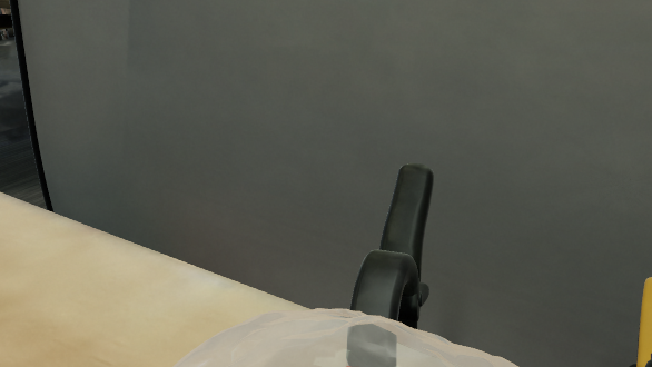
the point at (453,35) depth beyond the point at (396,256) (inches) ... 9
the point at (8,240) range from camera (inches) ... 14
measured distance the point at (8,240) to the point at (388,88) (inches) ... 14
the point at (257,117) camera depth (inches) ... 26
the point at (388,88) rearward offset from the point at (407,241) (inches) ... 9
